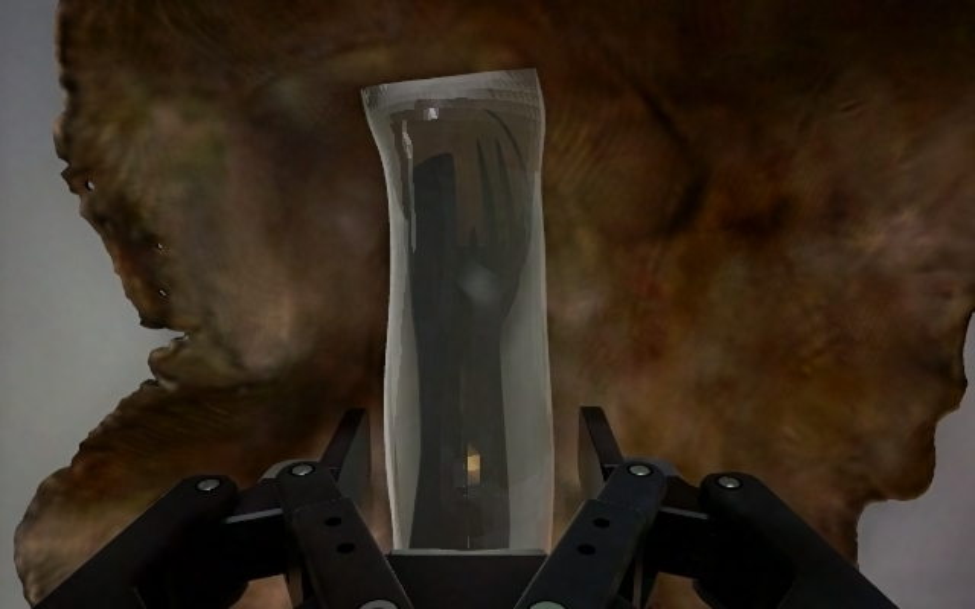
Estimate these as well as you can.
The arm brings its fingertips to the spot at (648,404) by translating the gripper 0.054 meters right, 0.005 meters up and 0.010 meters forward.
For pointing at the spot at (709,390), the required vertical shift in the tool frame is up.
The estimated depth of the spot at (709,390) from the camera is 0.205 meters.
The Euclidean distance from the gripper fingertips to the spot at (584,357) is 0.041 meters.
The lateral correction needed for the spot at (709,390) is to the right.
